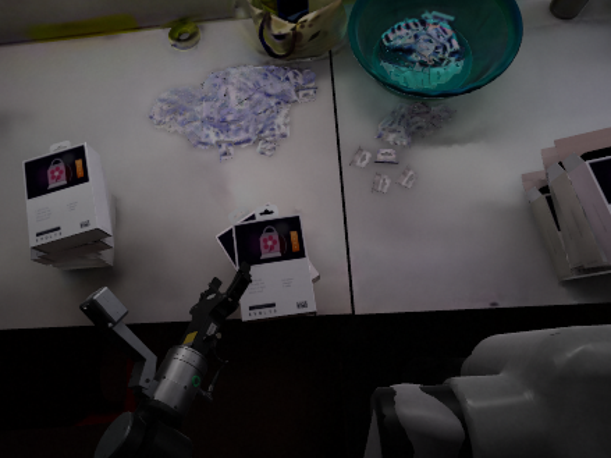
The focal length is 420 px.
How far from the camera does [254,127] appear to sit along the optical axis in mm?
949

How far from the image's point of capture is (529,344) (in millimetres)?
394

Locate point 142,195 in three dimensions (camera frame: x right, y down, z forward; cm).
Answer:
(-37.7, -7.7, 92.7)

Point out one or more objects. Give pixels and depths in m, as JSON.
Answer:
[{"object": "open box", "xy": [572, 216], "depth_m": 0.760}, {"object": "closed box", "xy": [280, 277], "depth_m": 0.662}]

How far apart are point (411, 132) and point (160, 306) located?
0.652 metres

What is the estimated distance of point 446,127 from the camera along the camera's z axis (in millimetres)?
953

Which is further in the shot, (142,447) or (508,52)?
(508,52)

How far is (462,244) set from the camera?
876 millimetres

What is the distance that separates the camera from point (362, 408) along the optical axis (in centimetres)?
126.5

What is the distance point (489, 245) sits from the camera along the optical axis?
873 mm

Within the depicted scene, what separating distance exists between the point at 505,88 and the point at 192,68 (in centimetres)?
73.3

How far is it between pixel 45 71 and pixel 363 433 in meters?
1.344

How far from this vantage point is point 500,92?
97.3 cm

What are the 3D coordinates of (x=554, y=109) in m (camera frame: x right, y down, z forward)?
(0.533, -0.259, 0.957)

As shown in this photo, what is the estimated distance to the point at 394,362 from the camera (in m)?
1.300

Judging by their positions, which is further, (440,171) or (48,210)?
(440,171)

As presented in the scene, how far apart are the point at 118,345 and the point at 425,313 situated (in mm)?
1048

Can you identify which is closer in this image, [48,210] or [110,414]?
[48,210]
